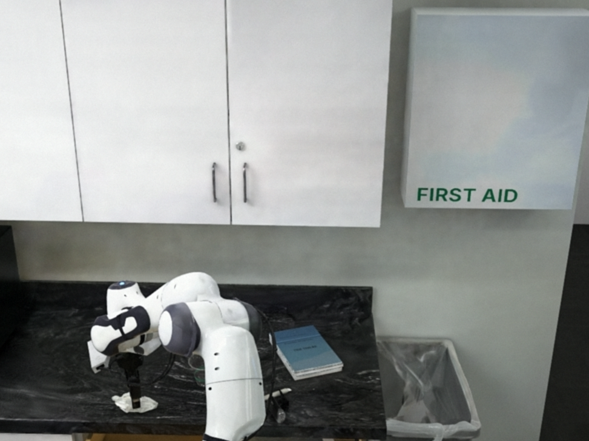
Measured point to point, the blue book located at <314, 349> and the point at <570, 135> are 0.97 meters apart.
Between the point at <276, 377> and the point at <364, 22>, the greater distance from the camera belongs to the point at <276, 377>.
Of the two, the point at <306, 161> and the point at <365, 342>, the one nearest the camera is the point at <306, 161>.
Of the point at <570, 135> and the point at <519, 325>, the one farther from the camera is the point at <519, 325>.
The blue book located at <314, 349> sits 2.35 meters from the camera.
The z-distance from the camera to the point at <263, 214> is 2.13 meters.
